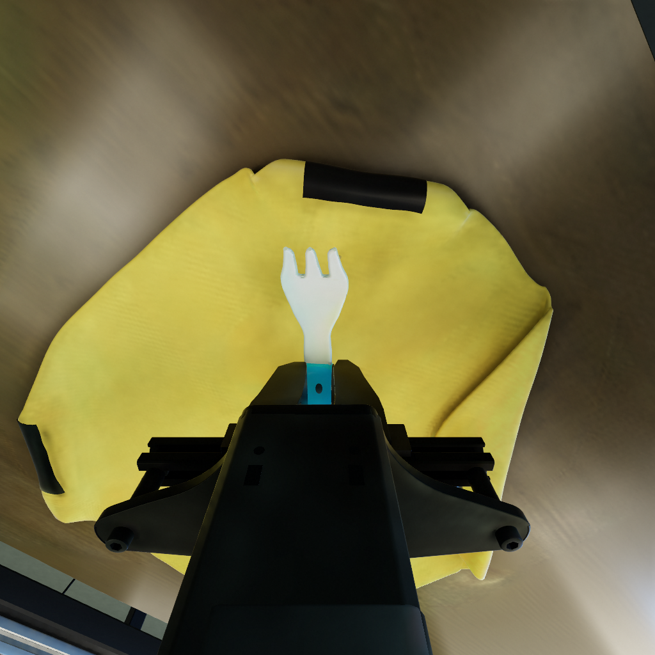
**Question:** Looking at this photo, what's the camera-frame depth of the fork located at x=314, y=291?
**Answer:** 122 mm

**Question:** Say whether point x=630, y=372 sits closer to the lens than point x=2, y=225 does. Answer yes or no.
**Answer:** no

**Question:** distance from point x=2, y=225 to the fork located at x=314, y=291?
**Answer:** 143 mm

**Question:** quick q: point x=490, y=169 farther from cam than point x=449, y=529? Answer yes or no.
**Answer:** yes

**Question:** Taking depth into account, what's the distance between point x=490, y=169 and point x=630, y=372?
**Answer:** 135 mm

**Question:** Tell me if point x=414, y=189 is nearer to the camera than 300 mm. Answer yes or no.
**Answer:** yes

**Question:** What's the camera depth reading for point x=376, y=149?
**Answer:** 141 mm

